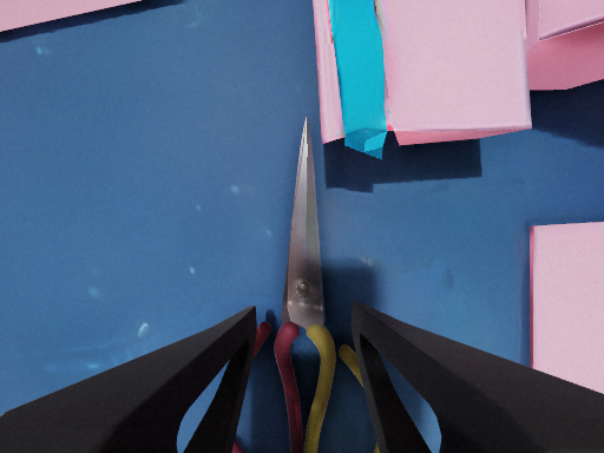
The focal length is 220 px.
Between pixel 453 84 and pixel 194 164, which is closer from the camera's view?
pixel 453 84

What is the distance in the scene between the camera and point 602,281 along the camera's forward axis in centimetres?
12.6

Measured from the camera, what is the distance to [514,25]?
0.089m

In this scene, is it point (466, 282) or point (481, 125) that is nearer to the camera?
point (481, 125)

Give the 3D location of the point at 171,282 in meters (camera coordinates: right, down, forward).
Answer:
(-0.076, 0.032, 0.128)

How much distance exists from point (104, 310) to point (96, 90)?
124mm

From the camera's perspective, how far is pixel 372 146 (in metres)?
0.094

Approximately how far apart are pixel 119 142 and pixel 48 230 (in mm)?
65

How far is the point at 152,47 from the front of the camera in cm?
11.9

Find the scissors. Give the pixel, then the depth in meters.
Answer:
(310, 304), 0.120 meters

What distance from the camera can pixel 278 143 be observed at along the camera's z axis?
12.3 centimetres

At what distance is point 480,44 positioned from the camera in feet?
0.294

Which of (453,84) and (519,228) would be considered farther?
(519,228)

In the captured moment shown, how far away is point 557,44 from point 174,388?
17.3 cm

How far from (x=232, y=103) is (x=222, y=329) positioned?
11.4cm

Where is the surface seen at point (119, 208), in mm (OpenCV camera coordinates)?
(-103, -10, 125)

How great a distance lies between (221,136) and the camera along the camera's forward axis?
0.123 m

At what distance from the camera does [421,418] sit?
0.438 feet
